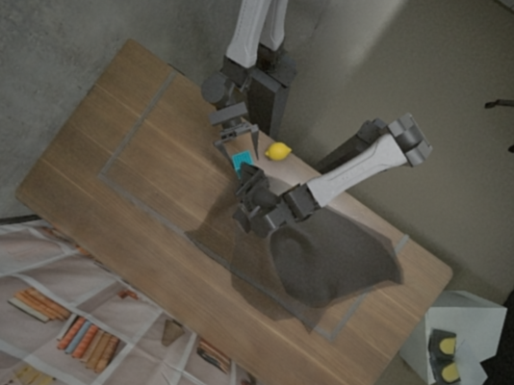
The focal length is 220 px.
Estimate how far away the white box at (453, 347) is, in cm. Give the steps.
True span ≈ 65.8 cm
Opposite edges: (427, 384), (488, 301)
Span in the image = √((488 - 427)² + (384 - 301)²) = 103 px
Depth = focal length · true span / span in the image = 220 · 65.8 / 103 = 140.5 cm
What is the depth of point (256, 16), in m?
0.472
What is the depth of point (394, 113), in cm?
168.9
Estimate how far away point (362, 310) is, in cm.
80.9
